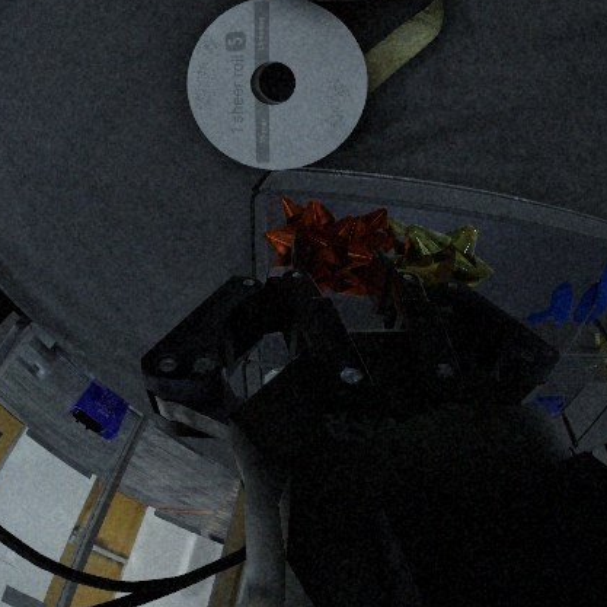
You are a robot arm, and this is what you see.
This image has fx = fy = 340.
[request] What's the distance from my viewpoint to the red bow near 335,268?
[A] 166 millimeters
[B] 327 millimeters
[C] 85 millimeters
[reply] A
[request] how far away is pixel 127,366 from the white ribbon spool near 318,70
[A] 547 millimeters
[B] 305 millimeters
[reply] B
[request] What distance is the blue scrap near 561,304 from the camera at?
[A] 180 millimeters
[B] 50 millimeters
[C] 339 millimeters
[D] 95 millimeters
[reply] A
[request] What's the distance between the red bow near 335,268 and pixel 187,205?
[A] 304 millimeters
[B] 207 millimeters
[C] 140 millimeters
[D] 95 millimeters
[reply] D
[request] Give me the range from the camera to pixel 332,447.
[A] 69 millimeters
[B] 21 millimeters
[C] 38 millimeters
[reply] A
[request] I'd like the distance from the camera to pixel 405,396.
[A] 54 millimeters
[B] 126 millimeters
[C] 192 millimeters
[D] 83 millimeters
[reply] D
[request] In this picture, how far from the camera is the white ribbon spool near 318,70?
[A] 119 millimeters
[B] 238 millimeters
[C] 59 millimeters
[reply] A
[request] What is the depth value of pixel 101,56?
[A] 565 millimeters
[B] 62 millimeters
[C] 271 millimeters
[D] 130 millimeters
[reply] D
